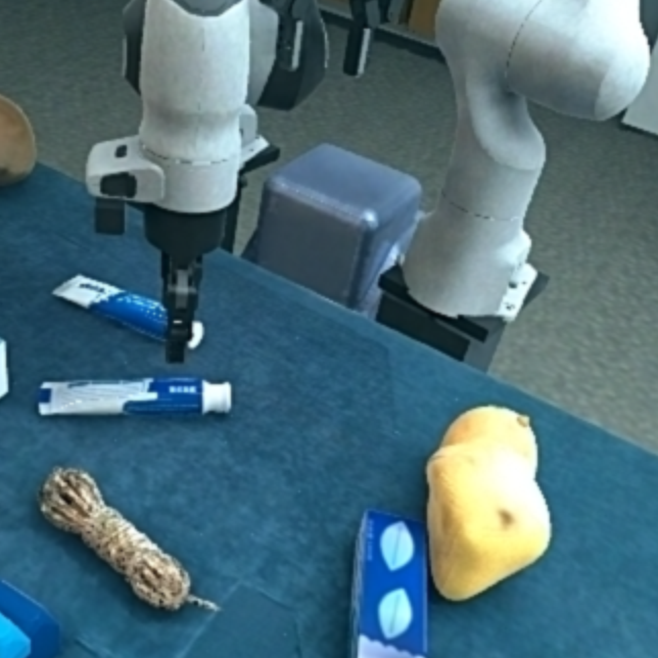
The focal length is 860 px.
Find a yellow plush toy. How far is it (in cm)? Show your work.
Position in the image: (479, 483)
Edges: (427, 507), (543, 498)
Size in the image = √((543 − 427)² + (507 − 498)²) = 116 px
Real size ≈ 10.3 cm
Depth = focal length × real size ÷ size in the image = 860 × 10.3 ÷ 116 = 76.4 cm
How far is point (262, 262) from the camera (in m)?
1.416
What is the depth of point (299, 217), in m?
1.333
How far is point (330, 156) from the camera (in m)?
1.413
